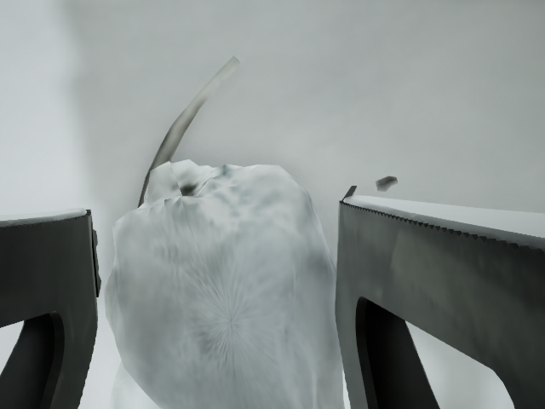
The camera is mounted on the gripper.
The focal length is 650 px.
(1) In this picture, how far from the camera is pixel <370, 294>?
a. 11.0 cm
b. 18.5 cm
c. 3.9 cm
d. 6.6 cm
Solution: d.
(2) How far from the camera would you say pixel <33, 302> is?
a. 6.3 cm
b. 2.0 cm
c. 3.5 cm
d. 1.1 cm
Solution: a.
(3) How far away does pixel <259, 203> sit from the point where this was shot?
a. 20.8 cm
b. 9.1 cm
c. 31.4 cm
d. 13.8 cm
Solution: b.
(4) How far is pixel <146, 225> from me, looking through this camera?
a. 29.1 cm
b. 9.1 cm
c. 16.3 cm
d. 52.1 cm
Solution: b.
